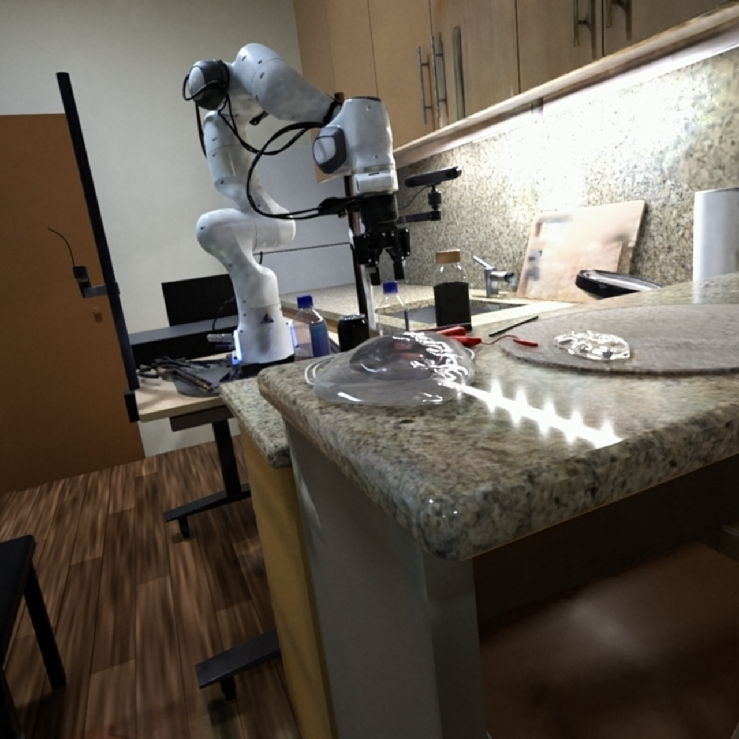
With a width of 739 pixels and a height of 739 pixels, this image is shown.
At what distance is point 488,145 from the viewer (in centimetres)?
209.8

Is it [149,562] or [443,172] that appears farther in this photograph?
[149,562]

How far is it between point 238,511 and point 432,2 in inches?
86.85

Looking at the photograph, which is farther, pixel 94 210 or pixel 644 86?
pixel 644 86

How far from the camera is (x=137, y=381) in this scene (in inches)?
58.14

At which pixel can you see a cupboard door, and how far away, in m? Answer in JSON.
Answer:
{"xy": [482, 73], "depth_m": 1.572}

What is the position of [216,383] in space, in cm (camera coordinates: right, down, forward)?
(-39.3, 3.6, 140.6)

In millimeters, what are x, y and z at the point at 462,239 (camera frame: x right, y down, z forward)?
(408, -567, 2389)

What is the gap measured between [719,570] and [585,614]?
0.214 metres

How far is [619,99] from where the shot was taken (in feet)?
5.022

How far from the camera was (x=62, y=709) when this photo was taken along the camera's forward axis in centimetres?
155.9

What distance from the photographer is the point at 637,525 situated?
3.036ft

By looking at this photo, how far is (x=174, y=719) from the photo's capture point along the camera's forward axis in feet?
4.850

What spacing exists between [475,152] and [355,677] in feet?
6.581

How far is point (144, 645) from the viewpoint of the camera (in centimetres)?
177.7

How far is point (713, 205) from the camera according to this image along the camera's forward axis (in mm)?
1181

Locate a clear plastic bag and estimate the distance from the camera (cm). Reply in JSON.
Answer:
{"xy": [389, 366], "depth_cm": 57.2}

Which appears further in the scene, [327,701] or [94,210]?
[94,210]

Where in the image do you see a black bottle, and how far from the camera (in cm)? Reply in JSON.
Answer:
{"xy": [453, 306], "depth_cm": 108.7}

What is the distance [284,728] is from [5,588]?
767 mm
